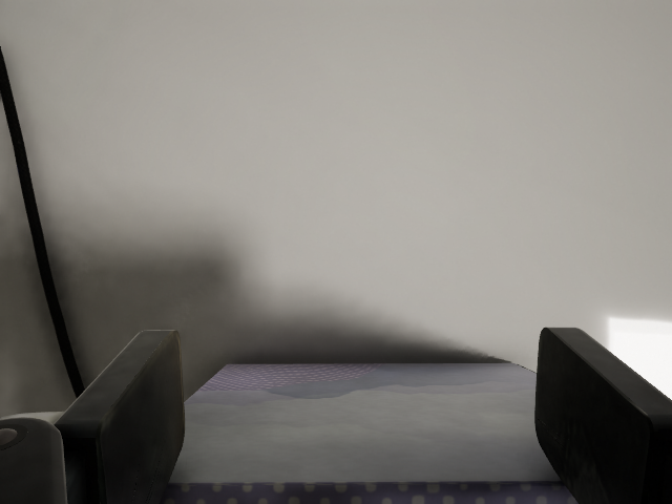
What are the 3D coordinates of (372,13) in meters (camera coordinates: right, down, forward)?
(0.014, -0.095, 0.228)

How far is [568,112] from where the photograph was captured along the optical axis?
0.747 feet

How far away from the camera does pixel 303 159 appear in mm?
225

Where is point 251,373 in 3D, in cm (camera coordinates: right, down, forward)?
(-2.9, 4.2, 20.0)

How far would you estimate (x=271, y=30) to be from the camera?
227 mm

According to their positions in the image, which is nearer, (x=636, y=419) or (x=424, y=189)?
(x=636, y=419)

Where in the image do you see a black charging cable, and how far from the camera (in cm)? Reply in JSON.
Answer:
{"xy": [61, 334], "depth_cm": 21.7}

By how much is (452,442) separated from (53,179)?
0.183 metres

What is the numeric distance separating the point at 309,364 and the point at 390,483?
4.96 inches

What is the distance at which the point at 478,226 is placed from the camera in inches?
8.87

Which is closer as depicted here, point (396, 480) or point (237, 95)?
point (396, 480)

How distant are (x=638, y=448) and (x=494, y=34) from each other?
0.642 ft

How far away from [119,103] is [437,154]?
0.126m

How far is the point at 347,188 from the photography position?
22.5 cm

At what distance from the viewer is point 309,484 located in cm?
9.4

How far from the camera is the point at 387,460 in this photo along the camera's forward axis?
105 millimetres

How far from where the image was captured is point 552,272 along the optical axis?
225 mm

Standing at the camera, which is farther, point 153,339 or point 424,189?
point 424,189
